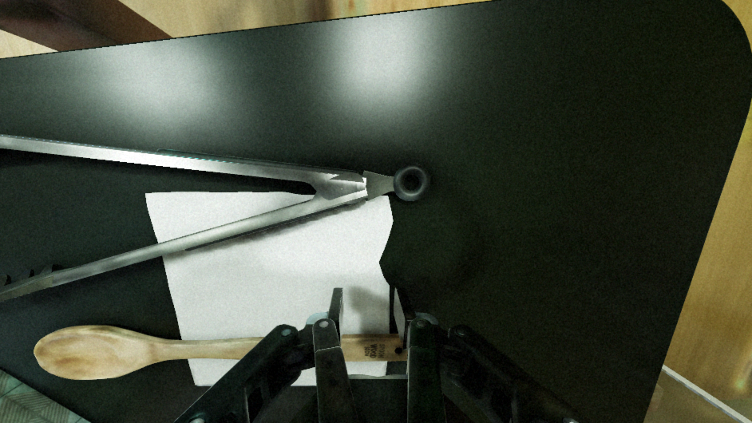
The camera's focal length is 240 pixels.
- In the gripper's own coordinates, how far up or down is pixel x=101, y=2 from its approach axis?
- up by 234 mm
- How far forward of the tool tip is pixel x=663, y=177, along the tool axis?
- 14 mm
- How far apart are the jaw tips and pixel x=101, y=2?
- 360 mm
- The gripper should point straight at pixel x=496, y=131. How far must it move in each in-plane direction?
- right by 80 mm and up by 113 mm
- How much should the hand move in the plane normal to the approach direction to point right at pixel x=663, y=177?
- right by 197 mm and up by 84 mm
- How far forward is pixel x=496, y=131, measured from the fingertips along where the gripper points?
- 14 mm
